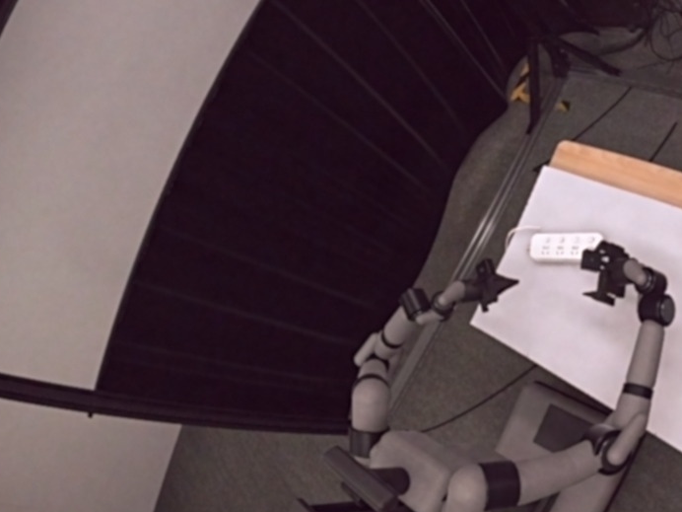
The range from the camera to point 287,136 is 1.54 meters.
Point 422,141 has a depth from the camera of 2.03 meters.
Given point 406,395 and point 550,287, the farther one from the lens is point 406,395.
